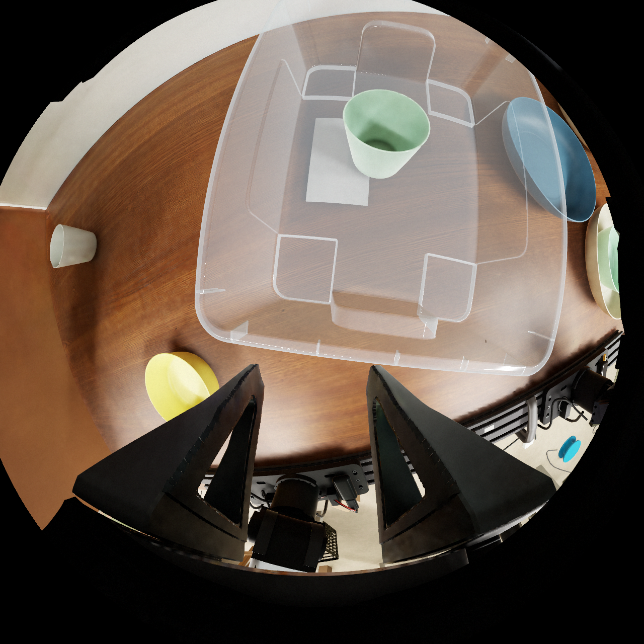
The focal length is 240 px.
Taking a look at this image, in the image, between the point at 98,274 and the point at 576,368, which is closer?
the point at 576,368

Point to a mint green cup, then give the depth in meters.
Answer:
(370, 122), 0.189 meters

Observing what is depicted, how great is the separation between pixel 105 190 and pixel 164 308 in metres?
0.291

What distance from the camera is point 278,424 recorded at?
0.314m

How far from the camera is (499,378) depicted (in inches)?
10.73

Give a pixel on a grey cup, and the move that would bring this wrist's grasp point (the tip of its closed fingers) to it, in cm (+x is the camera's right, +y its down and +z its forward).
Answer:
[72, 243], offset (-41.2, -15.4, 12.8)

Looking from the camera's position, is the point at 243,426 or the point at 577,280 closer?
the point at 243,426

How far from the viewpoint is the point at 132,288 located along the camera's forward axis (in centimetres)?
30.0

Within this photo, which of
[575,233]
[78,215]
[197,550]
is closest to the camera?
[197,550]

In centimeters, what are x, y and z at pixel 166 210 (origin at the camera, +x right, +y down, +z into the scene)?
(-22.6, -16.2, 27.2)

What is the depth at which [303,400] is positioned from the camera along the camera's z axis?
0.303m

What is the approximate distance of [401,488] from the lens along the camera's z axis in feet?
0.223

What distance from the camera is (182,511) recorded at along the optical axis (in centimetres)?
3.1

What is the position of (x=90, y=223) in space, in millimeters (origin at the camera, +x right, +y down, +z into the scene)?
(-455, -193, 288)

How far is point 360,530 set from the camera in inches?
51.12

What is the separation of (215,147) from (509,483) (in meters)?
0.396

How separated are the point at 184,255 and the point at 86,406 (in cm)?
52.7

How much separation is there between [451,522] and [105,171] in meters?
0.603

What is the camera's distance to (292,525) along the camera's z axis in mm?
192
